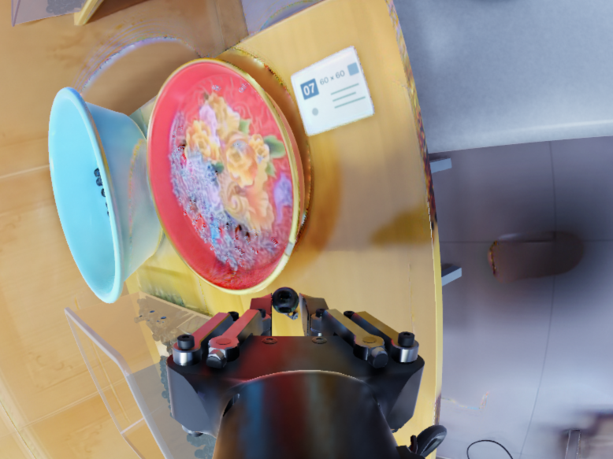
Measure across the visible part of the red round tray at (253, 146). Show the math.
Real span ~ 21.7 cm
Edge pixels: (202, 58), (249, 294)
Span in pixels = sqrt((249 - 202)**2 + (294 - 58)**2) = 241 px
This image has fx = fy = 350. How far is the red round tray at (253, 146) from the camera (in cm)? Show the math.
Depth = focal length * real span / span in pixels = 350 * 21.7 / 241 = 31.5 cm
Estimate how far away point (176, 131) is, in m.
0.370
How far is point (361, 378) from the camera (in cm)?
10.2
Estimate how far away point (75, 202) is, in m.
0.558
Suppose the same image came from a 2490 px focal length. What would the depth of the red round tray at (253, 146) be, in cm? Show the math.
Depth = focal length * real span / span in pixels = 2490 * 21.7 / 241 = 224.2 cm
